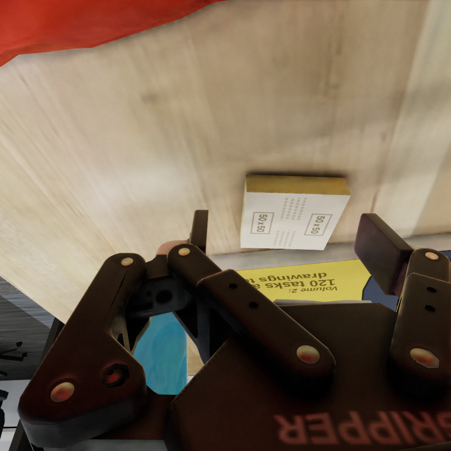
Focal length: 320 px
> whats the distance to the point at <44, 203> from the gripper fingers
Use inches.
5.1 in.
> How far must the fingertips go to be at the point at <82, 161> (inches)?
4.0 in.
> How far should I advance the hand so its fingertips are level with the point at <27, 206> (inches)?
0.8 in.
> If I want the fingers aimed exactly at the point at <27, 206>, how do I shift them without going forward (inches)?
5.5 in to the left / 0.0 in up.
